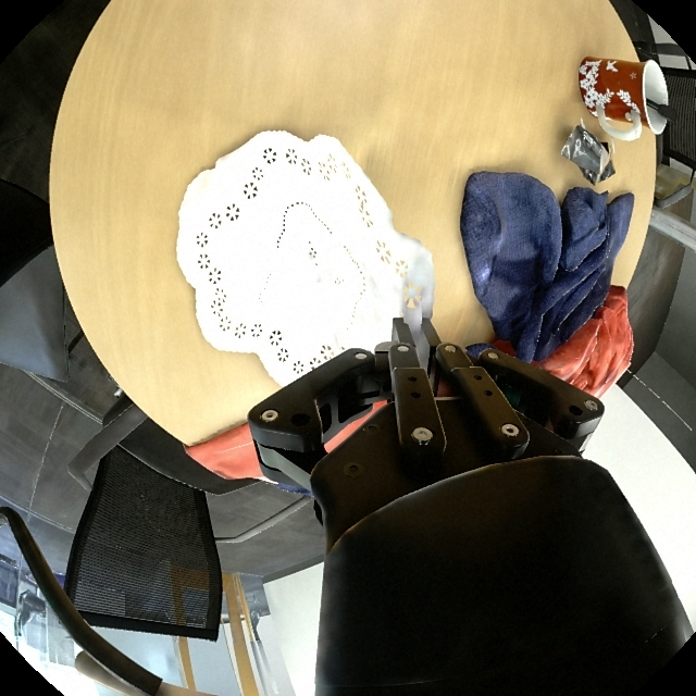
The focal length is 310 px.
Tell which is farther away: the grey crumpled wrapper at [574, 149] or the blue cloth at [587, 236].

blue cloth

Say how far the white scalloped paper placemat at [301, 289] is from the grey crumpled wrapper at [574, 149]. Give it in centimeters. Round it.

33

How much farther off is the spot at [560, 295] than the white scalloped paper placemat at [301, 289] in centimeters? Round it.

6

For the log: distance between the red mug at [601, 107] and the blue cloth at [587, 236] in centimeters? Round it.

17

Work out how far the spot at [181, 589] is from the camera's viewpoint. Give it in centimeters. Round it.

53

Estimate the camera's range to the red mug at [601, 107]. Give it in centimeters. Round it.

19

